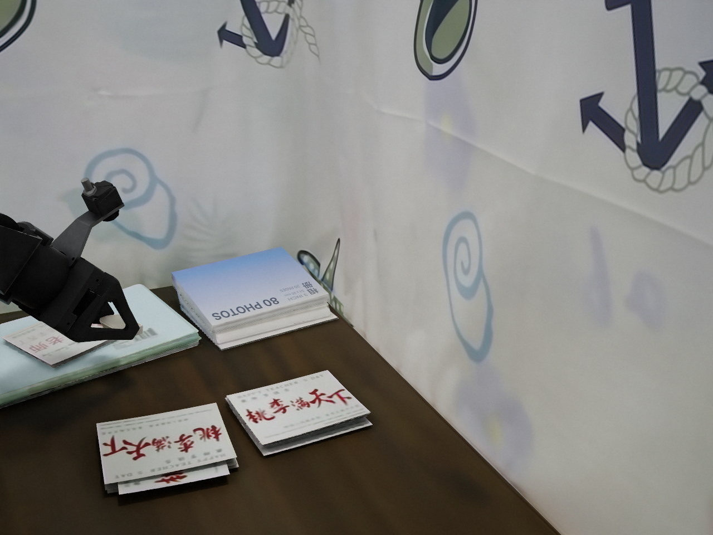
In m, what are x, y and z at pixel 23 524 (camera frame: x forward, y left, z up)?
(0.645, 0.262, -0.202)

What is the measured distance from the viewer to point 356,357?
2.955 feet

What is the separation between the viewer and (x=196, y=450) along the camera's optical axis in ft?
2.357

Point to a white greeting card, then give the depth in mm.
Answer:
(130, 456), 709 mm

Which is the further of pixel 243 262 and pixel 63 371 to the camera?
pixel 243 262

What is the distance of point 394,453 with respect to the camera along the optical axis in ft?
2.433

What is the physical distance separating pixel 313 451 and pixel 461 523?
0.154m

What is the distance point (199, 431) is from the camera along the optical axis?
744mm

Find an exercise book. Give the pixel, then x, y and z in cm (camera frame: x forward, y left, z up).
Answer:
(135,363), at (87.2, 23.5, -10.2)

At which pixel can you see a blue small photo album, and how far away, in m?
(292, 287), 0.994 m

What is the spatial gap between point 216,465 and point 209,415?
71mm

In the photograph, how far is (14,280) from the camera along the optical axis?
691 millimetres

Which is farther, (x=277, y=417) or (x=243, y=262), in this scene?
(x=243, y=262)

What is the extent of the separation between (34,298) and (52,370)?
137 millimetres

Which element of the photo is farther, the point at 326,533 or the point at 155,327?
the point at 155,327

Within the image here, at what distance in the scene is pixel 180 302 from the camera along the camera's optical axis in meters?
0.999

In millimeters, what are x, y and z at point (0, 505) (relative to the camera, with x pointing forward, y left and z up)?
(665, 289, -193)

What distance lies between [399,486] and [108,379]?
335 mm

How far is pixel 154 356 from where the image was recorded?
0.885 metres

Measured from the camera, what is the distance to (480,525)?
2.154 ft
